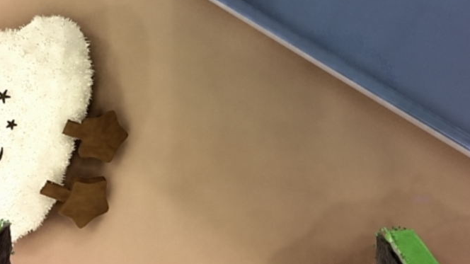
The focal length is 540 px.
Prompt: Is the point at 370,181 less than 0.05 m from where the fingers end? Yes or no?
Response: no

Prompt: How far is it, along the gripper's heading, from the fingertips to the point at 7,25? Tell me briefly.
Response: 0.129 m or so.

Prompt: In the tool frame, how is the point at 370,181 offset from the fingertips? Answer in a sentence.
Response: Using the gripper's own axes, the move from the fingertips to the point at 370,181 is 0.069 m to the right, 0.018 m down and 0.089 m forward.

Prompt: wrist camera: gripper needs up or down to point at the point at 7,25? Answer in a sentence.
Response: Camera frame says up.

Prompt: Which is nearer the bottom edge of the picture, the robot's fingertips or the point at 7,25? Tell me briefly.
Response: The robot's fingertips are nearer the bottom of the picture than the point at 7,25.

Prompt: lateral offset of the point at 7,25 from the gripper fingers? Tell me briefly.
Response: Roughly 0.097 m to the left for the point at 7,25.

